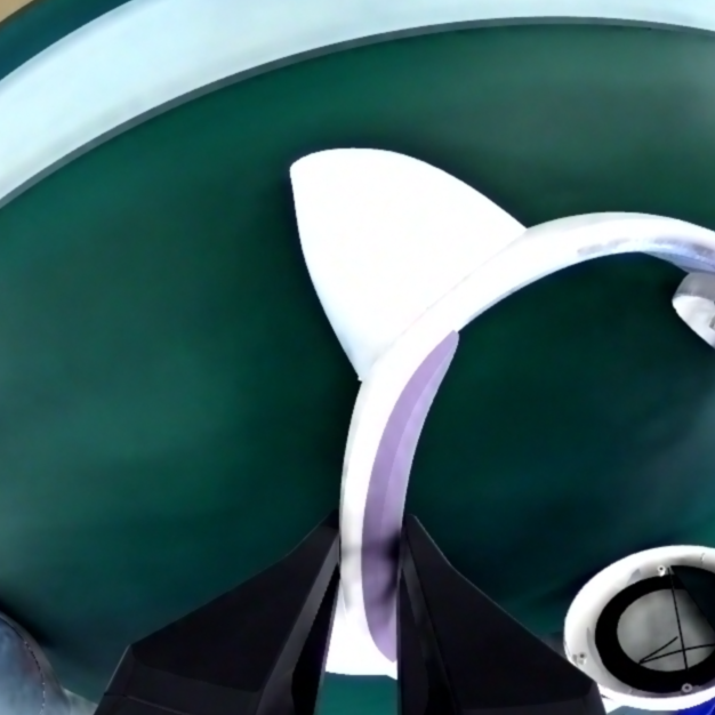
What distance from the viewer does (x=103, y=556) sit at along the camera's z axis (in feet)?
0.426

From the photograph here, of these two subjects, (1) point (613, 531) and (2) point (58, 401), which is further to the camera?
(1) point (613, 531)

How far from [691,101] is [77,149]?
0.193 m

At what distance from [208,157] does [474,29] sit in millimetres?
80

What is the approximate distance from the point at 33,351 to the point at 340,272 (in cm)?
9.9

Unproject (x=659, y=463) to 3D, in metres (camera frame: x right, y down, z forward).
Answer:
(0.121, 0.041, 0.141)

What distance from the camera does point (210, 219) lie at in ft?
0.341

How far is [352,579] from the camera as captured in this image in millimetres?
97

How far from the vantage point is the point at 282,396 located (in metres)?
0.119

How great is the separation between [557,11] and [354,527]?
149 millimetres

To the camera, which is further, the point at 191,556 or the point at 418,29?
the point at 191,556

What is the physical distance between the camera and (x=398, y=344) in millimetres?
82

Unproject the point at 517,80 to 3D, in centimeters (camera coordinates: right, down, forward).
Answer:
(4.4, -7.8, 9.9)

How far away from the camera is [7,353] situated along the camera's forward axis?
107 millimetres

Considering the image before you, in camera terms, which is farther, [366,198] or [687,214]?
[687,214]

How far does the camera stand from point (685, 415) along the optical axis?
136 millimetres

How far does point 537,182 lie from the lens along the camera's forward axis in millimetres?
108
